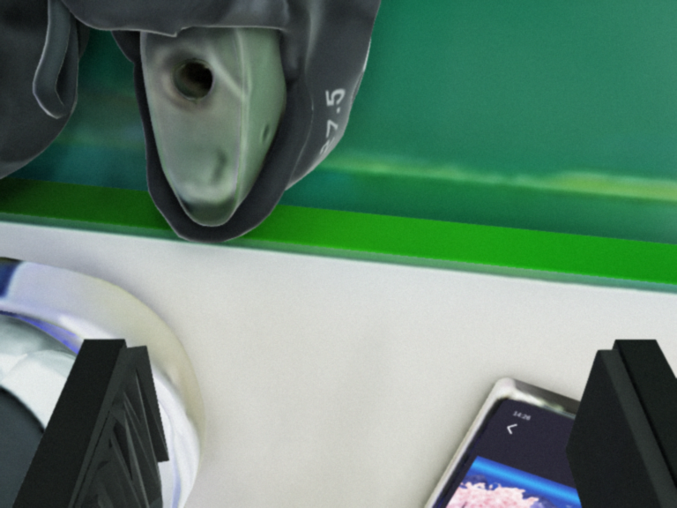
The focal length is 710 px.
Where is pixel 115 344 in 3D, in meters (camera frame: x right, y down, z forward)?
(-0.035, 0.014, 0.112)

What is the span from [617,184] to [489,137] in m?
0.052

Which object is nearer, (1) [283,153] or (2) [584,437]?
(2) [584,437]

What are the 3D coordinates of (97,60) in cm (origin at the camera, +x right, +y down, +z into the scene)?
(-9.3, -7.5, 27.5)

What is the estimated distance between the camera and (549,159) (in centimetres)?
26.8

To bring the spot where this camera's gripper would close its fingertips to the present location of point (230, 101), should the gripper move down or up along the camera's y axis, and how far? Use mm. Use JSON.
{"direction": "up", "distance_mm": 63}

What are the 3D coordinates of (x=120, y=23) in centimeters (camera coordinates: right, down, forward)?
(-4.4, -4.7, 14.3)

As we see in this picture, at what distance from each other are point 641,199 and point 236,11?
182mm

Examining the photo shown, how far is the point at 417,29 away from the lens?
251 mm

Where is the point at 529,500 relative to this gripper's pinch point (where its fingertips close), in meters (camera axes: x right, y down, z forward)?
(0.072, 0.074, 0.163)

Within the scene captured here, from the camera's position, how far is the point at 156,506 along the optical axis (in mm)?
278

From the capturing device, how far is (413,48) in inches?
10.02

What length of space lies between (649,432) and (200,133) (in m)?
0.127

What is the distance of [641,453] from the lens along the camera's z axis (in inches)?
3.84

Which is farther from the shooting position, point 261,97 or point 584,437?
point 261,97

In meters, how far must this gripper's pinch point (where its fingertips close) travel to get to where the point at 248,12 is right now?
0.091

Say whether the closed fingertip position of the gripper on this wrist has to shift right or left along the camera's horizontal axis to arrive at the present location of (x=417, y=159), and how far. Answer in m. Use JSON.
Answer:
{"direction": "right", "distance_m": 0.026}

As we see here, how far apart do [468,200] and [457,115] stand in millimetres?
35

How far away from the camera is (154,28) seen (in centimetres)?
15.0

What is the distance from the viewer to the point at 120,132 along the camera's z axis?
0.289 meters

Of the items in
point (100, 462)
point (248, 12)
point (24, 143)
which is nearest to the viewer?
point (100, 462)

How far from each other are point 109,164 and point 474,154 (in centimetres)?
15.0

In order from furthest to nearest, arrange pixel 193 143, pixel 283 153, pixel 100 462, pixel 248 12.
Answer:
pixel 283 153 → pixel 193 143 → pixel 248 12 → pixel 100 462

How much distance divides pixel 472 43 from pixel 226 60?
0.113m

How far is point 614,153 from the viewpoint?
26.3 cm

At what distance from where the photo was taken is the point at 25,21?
22.5 cm

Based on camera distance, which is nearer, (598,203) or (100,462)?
(100,462)
